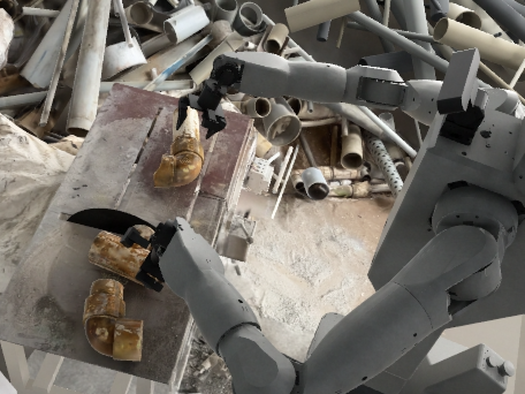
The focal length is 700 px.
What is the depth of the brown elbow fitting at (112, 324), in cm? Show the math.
Physical size ≈ 18.8 cm
Endpoints: (112, 280), (112, 359)
Apparent size = 359 - 280 = 79 px
Depth = focal length * physical size / apparent size = 700 * 18.8 / 79 = 166.6 cm
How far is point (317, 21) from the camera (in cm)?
317.8
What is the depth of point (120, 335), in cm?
154.2
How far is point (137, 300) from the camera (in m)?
1.71
